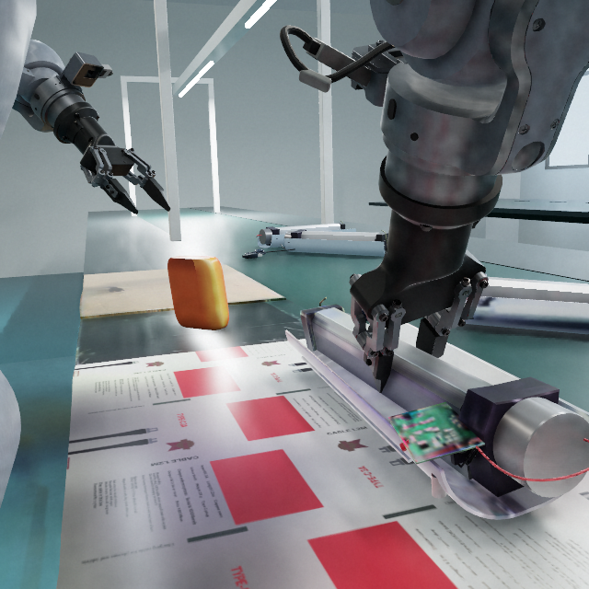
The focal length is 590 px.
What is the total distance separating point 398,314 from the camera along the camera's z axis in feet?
1.257

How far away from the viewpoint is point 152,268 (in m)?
1.521

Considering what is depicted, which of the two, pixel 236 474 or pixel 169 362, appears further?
pixel 169 362

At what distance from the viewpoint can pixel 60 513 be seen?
178.3 cm

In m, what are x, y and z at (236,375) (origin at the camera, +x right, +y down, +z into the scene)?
(-0.062, 0.087, 0.638)

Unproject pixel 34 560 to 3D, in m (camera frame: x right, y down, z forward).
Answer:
(-0.682, 0.699, 1.560)

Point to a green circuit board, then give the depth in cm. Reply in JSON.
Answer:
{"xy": [429, 429], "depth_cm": 35.7}

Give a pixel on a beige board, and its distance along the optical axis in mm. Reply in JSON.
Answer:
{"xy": [129, 300], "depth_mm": 1070}

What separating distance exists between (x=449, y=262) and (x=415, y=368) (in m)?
0.093

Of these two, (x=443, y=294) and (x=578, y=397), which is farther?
(x=578, y=397)

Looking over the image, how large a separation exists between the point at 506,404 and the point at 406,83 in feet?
0.609

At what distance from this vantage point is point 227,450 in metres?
0.459

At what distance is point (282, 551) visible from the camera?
330 millimetres

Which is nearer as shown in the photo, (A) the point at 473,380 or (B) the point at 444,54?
(B) the point at 444,54

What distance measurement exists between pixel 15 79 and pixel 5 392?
7.67 inches

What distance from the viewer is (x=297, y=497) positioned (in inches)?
15.24

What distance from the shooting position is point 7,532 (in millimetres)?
1694

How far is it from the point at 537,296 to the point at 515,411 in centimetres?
49.6

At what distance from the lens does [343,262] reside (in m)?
1.532
